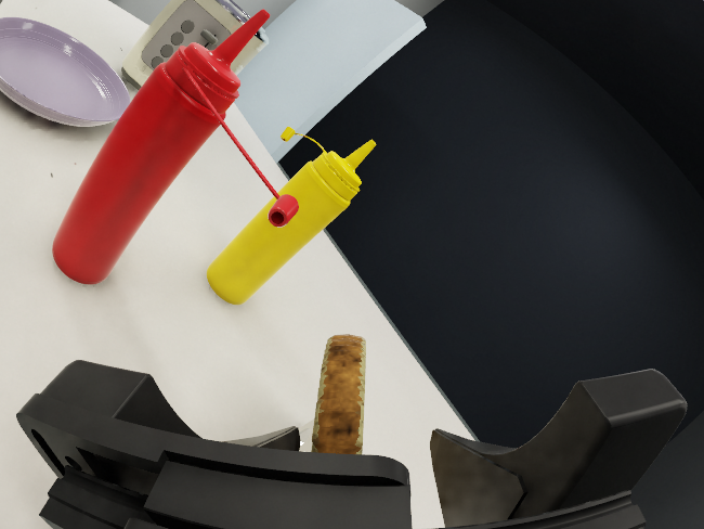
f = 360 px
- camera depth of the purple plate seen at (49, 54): 26 cm
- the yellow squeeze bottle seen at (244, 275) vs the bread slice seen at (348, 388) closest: the bread slice
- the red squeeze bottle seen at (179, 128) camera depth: 15 cm
